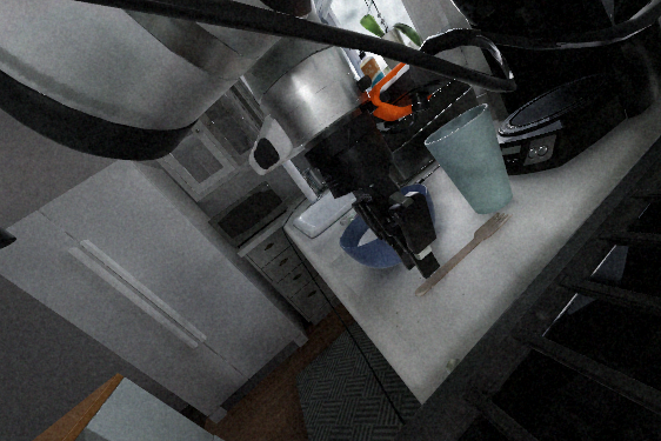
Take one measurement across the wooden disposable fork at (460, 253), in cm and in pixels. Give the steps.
Actual size ≈ 15.7 cm
Edge pixels: (415, 293), (504, 215)
Size in pixels = sqrt((504 - 415)^2 + (293 - 215)^2) = 118 px
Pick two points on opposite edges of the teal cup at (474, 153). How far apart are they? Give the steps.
Actual size ≈ 14.3 cm
Edge pixels: (452, 120), (508, 203)
Size in pixels = sqrt((508 - 452)^2 + (203 - 120)^2) = 100 px
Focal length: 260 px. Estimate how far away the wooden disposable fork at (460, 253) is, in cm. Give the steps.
Distance from the camera = focal length * actual size / size in pixels = 260 * 15.7 / 118 = 34.6 cm
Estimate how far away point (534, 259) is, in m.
0.262
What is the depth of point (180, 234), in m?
1.755
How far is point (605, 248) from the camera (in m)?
0.194
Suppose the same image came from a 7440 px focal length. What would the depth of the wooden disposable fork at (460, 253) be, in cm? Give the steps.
Distance from the camera = focal length * actual size / size in pixels = 7440 * 15.7 / 118 = 989.9 cm
